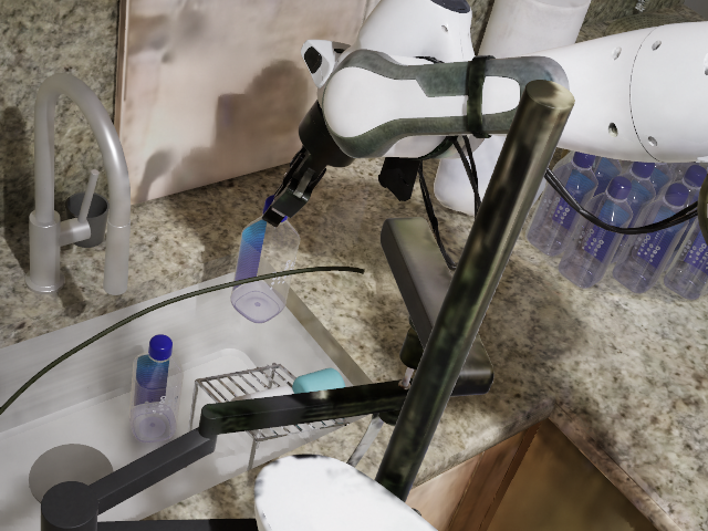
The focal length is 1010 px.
1. Give the 3D distance separating the dish rack near (219, 377) and the water bottle near (164, 394).
They're about 0.10m apart.
2. From where this photo was taken, how far away is the dish rack near (219, 377)?
It's 1.30m away.
3. Quick one: depth of the water bottle near (164, 394)?
Close to 1.35m.
4. How far away does point (332, 329) sit from the point where this was shot?
1.35m or so.
5. Point (604, 53) vs point (477, 145): is the first one farther from the camera?
no
6. Work out whether point (1, 293) or point (454, 357) is the more distant one.
Point (1, 293) is further away.
